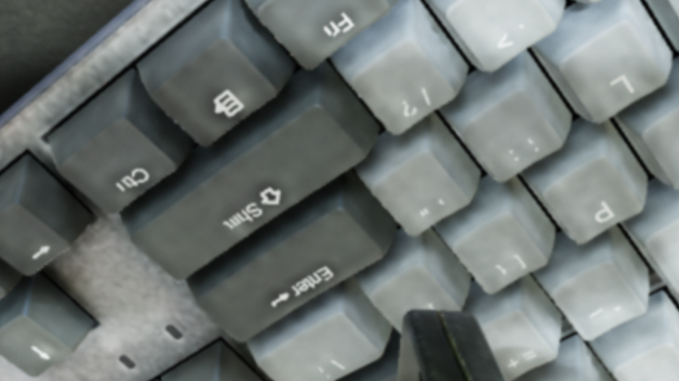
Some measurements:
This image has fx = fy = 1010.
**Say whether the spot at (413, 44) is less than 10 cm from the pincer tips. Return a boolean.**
True

